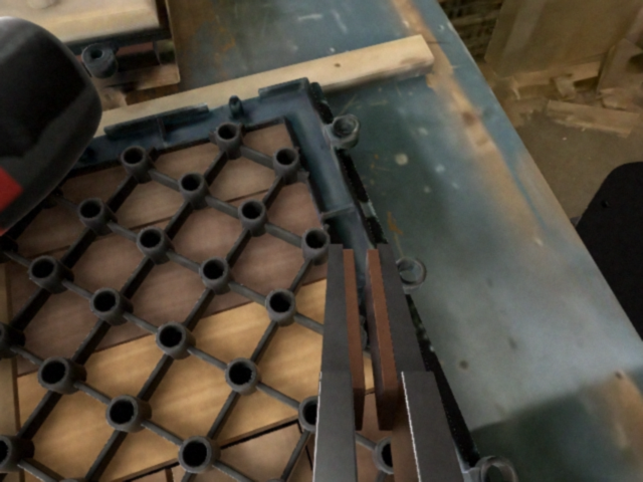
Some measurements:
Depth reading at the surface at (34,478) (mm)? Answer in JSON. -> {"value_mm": 171}
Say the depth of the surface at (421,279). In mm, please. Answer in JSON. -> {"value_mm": 188}
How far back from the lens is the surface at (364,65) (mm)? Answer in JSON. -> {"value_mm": 272}
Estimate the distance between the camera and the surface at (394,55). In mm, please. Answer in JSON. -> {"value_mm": 275}
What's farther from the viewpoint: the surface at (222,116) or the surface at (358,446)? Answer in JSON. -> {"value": "surface at (222,116)"}
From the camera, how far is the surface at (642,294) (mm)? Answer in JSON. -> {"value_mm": 715}
